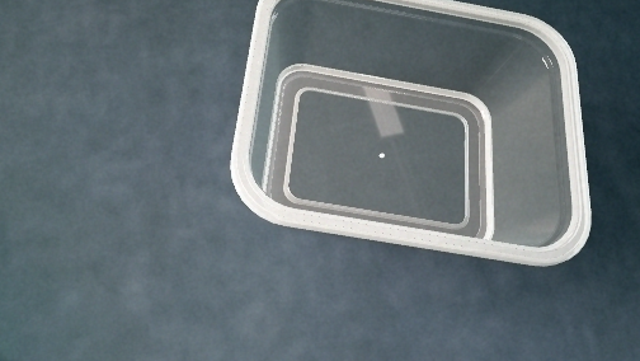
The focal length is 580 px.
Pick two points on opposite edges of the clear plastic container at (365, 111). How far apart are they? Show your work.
Actual size ≈ 14.3 cm
Edge pixels: (242, 90), (583, 147)
Size in the image = √((583 − 242)² + (147 − 90)²) = 346 px
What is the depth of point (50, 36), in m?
0.292
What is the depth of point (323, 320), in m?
0.254
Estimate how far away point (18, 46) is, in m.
0.287
